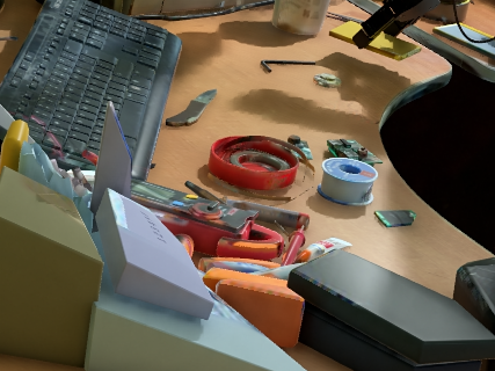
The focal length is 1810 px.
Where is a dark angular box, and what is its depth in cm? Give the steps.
Pixel: (437, 324)
Endpoints: (309, 260), (483, 359)
Size in pixels = √((483 - 309)² + (359 - 260)²) = 200 px
Real size ≈ 16.3 cm
Depth = focal length · real size / size in pixels = 1810 · 16.3 / 200 = 147.5 cm
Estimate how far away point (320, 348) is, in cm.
141.0
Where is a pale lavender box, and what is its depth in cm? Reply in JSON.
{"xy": [166, 264], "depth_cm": 133.9}
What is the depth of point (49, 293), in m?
1.300
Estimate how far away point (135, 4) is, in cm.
208.8
